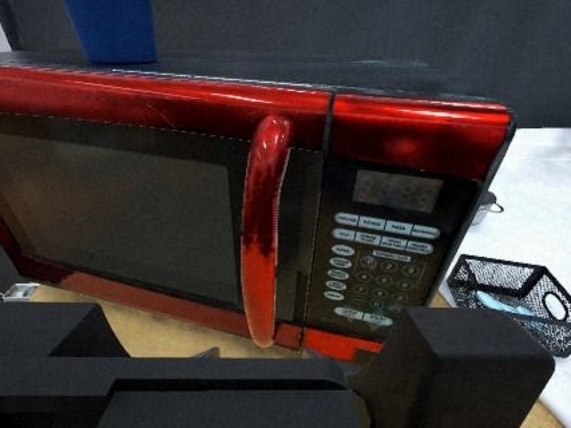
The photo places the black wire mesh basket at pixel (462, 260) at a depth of 39 cm.
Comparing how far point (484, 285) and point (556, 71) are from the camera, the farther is point (556, 71).
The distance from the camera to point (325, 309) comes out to 26 cm.
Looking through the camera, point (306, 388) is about 4 cm away.
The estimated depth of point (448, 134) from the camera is 15 cm.
